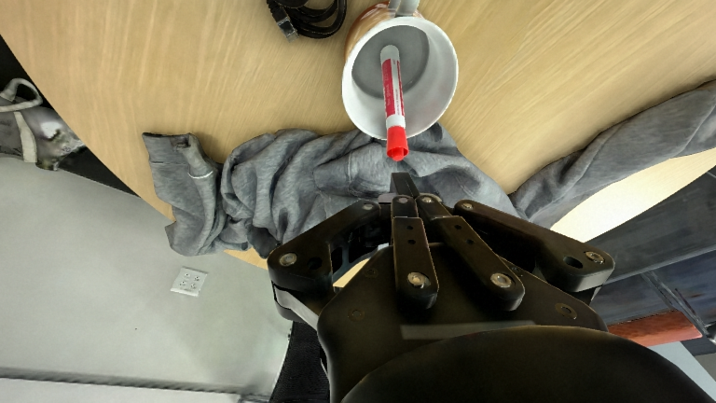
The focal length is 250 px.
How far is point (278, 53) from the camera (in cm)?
25.8
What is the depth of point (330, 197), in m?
0.294
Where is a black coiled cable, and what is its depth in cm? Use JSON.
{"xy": [288, 25], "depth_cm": 22.4}
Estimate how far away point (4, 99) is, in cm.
97.6
